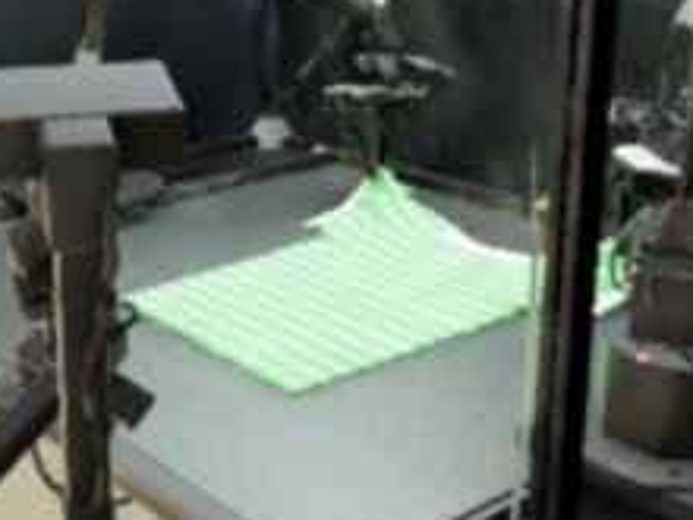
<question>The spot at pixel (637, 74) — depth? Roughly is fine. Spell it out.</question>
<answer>one hundred forty-eight centimetres</answer>
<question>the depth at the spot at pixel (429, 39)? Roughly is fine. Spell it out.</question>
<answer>one hundred seventy-two centimetres</answer>
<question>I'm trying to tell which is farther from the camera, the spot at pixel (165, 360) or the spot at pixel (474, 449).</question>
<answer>the spot at pixel (165, 360)</answer>
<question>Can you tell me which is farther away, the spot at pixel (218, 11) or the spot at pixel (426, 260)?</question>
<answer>the spot at pixel (218, 11)</answer>
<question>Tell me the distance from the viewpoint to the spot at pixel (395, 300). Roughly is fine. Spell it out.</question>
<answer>one hundred thirty-five centimetres</answer>
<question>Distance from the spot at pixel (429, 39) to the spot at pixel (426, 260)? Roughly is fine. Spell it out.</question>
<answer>forty centimetres</answer>
